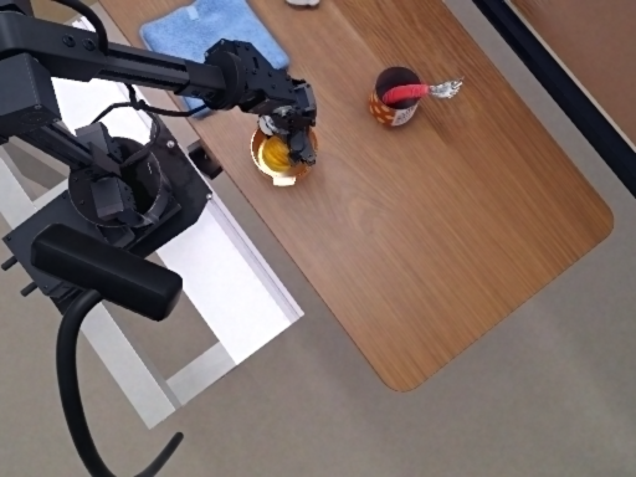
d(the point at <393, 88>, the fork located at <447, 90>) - 8.6 cm
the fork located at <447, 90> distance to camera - 67.5 cm
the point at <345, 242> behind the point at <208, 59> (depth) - 24.9 cm
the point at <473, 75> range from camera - 77.3 cm
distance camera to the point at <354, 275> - 72.7 cm
